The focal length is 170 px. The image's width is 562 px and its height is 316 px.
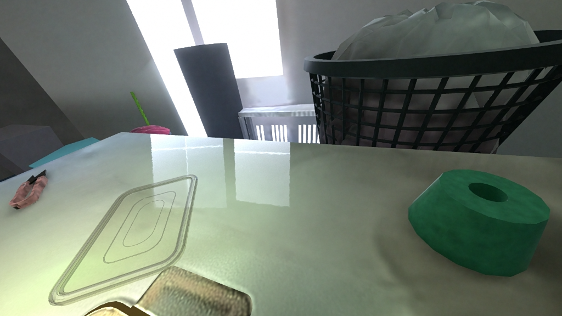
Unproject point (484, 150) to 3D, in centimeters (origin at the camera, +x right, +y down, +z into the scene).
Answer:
(32.9, -1.3, 27.6)

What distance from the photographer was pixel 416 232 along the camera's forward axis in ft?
0.441

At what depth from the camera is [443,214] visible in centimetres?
11.7

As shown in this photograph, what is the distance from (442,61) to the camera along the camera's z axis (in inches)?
7.53

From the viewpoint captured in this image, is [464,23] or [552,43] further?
[464,23]

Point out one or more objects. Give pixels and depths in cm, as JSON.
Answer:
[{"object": "tall dark grey column", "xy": [221, 85], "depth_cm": 98.8}, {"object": "clear plastic lid", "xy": [133, 228], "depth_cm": 16.9}]

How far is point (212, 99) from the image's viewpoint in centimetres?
100.2

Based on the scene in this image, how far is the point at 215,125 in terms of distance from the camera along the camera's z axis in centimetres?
109.1

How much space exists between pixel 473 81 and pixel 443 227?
0.201m

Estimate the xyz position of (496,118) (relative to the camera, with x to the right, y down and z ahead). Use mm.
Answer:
(297, -54, 234)

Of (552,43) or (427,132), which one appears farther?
(427,132)

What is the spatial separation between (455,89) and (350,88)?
0.409 feet

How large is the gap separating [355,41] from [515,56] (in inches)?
7.60

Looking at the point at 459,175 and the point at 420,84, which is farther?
the point at 420,84

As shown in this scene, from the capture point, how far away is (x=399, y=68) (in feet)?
0.693

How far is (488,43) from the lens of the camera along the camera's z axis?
227mm

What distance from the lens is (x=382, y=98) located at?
0.820 ft

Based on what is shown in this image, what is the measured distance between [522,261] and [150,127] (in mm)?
1726
